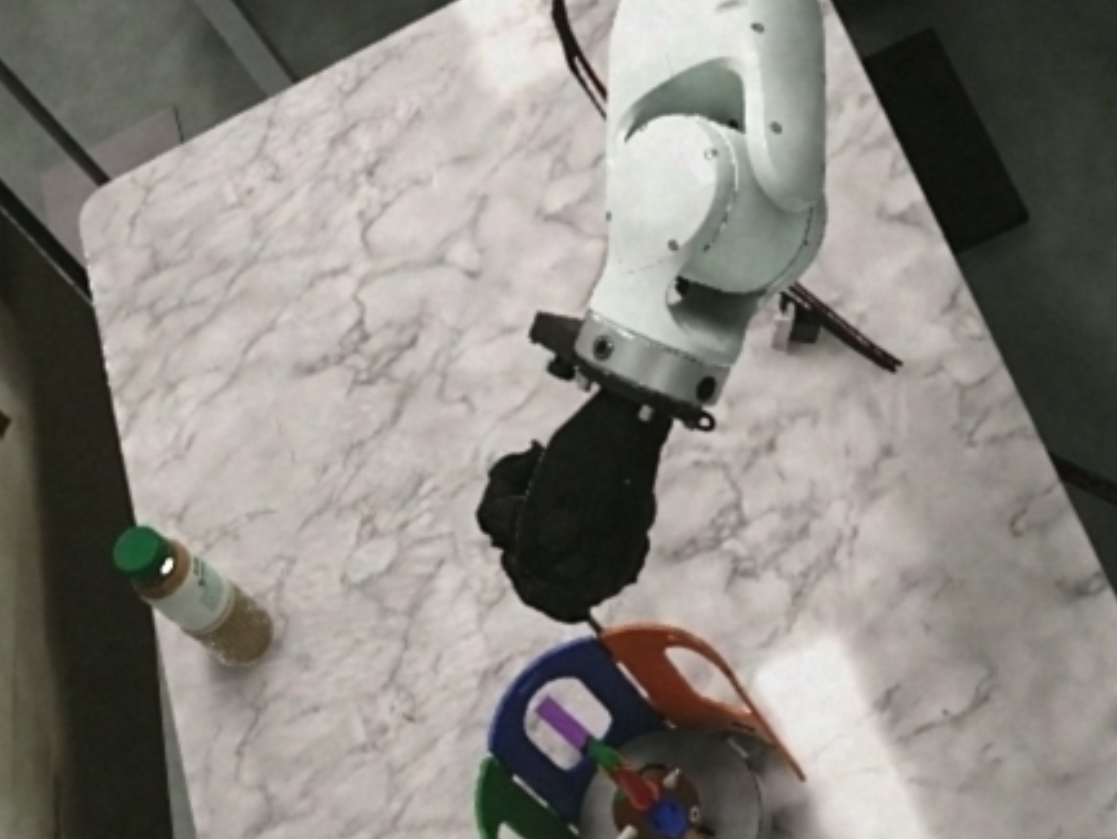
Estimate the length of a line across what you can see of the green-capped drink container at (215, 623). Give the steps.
Real size ~ 5.2 cm
Edge pixels: (172, 621), (214, 568)
Size in pixels = sqrt((214 - 172)**2 + (621 - 568)**2) = 68 px
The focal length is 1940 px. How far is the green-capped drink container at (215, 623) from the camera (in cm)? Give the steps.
Distance from the camera = focal length * real size / size in pixels = 1940 * 5.2 / 68 = 148.4 cm
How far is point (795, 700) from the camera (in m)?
1.356
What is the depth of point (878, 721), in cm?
132.6
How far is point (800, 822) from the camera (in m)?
1.319
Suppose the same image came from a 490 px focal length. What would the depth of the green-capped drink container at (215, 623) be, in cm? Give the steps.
Distance from the camera = focal length * real size / size in pixels = 490 * 5.2 / 68 = 37.5 cm
